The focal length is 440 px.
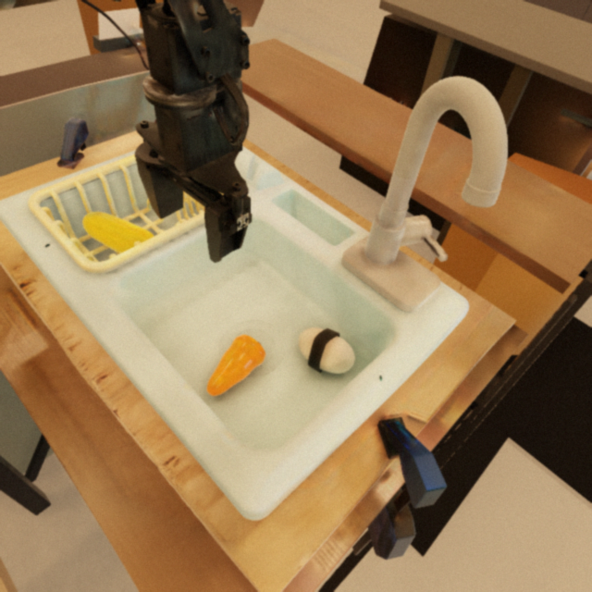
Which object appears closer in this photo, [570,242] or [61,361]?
[61,361]

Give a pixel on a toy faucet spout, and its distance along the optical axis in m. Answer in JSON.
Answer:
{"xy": [488, 114], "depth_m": 0.249}

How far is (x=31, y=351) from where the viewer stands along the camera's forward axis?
16.93 inches

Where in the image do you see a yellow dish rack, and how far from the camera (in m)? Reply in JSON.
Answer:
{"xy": [182, 225], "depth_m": 0.414}

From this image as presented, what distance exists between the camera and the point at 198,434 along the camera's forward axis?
0.295 metres

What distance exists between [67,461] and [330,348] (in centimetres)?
24.0

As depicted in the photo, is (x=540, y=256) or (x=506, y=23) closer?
(x=540, y=256)

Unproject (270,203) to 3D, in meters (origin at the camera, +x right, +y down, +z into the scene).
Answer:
(-0.027, -0.096, 0.459)

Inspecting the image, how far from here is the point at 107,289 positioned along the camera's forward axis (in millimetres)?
367

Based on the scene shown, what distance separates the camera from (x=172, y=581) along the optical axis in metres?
0.320

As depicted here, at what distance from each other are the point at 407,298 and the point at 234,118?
0.674ft

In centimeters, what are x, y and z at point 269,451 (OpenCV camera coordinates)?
(-1.8, 10.4, 29.2)

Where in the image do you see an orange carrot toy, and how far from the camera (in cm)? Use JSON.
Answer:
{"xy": [237, 368], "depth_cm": 36.9}

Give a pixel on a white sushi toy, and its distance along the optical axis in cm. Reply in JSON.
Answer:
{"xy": [326, 341], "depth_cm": 37.8}

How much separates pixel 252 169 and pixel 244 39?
0.866ft

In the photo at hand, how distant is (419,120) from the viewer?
30.3 cm

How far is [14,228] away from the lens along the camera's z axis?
0.403m

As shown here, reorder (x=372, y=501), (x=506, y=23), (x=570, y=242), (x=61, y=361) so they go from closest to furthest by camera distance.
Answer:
(x=372, y=501) < (x=61, y=361) < (x=570, y=242) < (x=506, y=23)

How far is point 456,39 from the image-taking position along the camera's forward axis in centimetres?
123.9

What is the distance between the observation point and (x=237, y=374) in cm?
36.9

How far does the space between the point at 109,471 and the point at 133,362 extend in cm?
11.0
